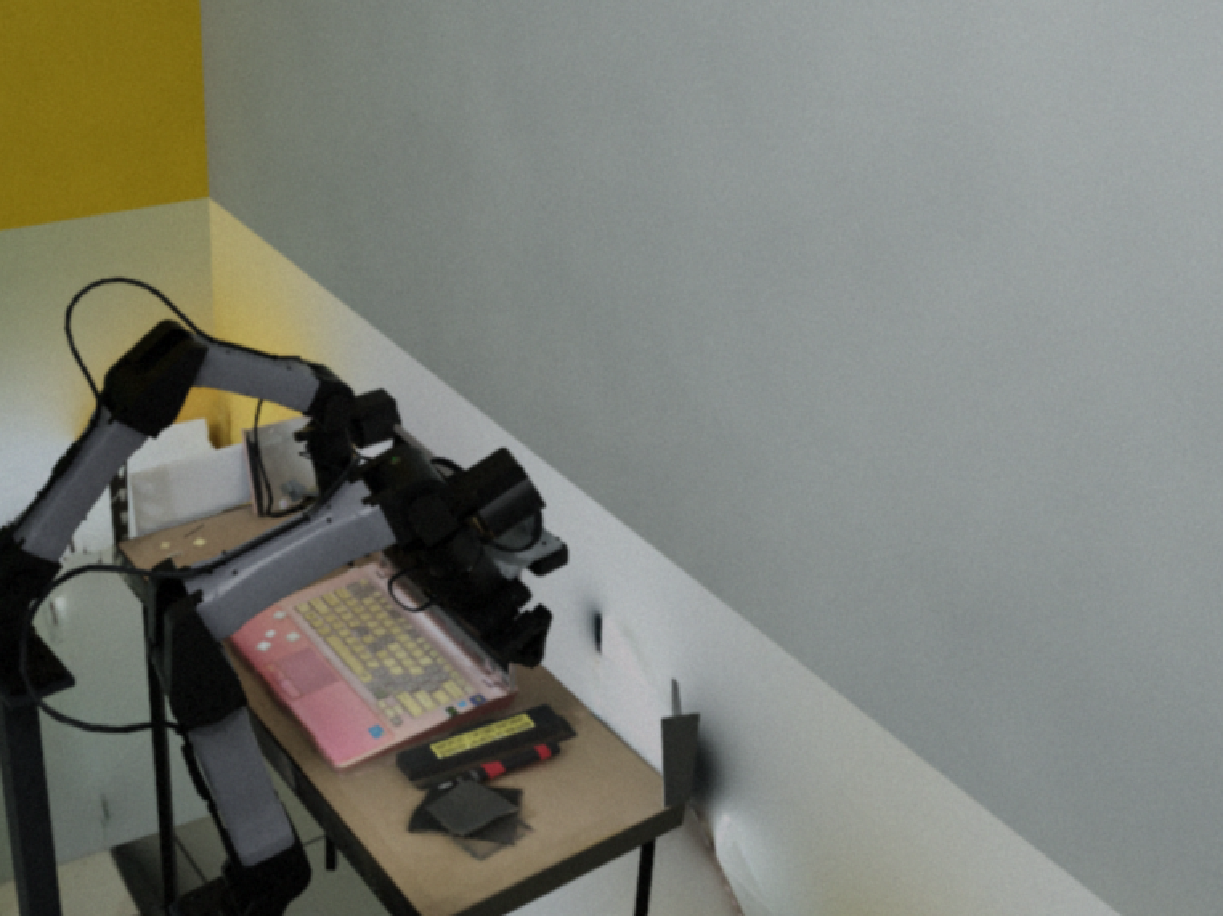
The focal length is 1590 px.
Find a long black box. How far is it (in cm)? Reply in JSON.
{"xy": [535, 725], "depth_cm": 197.6}
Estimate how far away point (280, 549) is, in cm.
142.0
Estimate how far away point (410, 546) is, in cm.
151.0
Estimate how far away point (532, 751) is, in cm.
193.7
